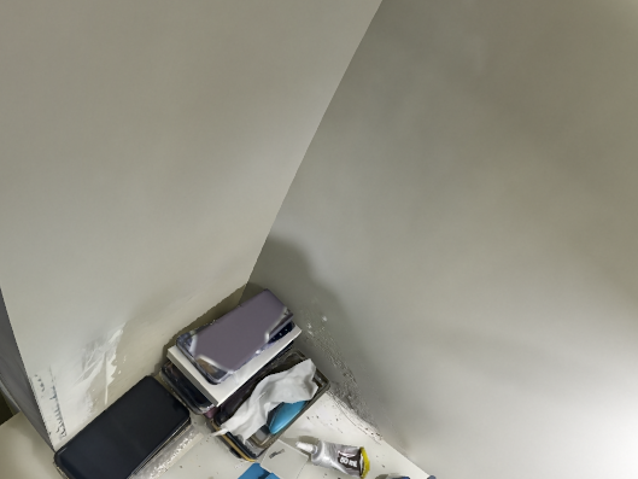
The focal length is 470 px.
Measure point (193, 378) to the black phone at (88, 455), straight line. Answer: 154 mm
Which one is closer to the lens, the black phone at (88, 455) or point (292, 339), in this image? Answer: the black phone at (88, 455)
Tell me how far into the scene point (235, 344) sits, measured from the camera. Answer: 534 mm
What is the distance between the camera and point (240, 461)? Answer: 527 mm
Depth reading at the white box at (216, 392)? Answer: 495 mm
